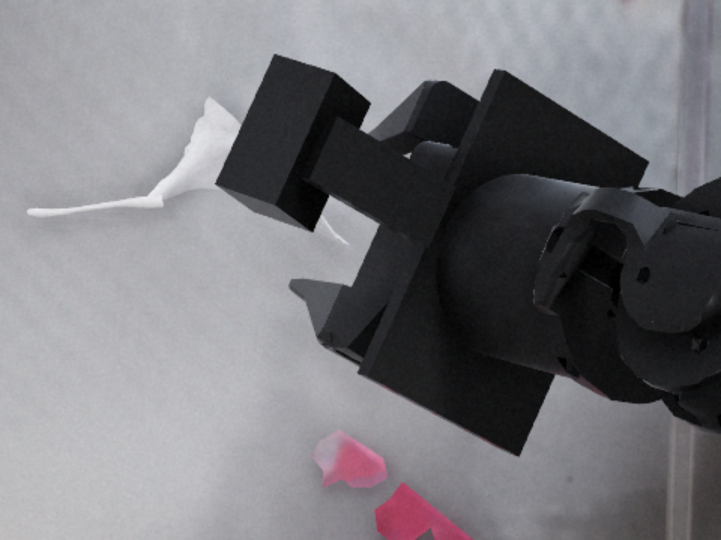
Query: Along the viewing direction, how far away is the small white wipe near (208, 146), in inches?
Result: About 39.8in.
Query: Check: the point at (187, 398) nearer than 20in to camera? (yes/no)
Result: No.
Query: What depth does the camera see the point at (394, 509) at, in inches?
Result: About 39.3in.
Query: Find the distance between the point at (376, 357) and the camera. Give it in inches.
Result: About 33.4in.
